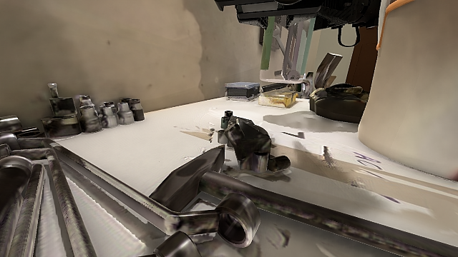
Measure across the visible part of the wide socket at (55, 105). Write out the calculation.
True size ≈ 7.2 cm
Opposite edges: (50, 83), (64, 138)
Size in pixels = √((64 - 50)² + (138 - 83)²) = 57 px
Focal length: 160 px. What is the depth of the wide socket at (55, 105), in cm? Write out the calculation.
Depth = focal length · true size / size in pixels = 160 · 7.2 / 57 = 20.2 cm
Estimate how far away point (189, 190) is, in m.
0.115
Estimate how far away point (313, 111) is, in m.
0.422
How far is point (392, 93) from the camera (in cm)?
18.7
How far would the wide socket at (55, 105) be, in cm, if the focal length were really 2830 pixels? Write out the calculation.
Depth = focal length · true size / size in pixels = 2830 · 7.2 / 57 = 357.5 cm
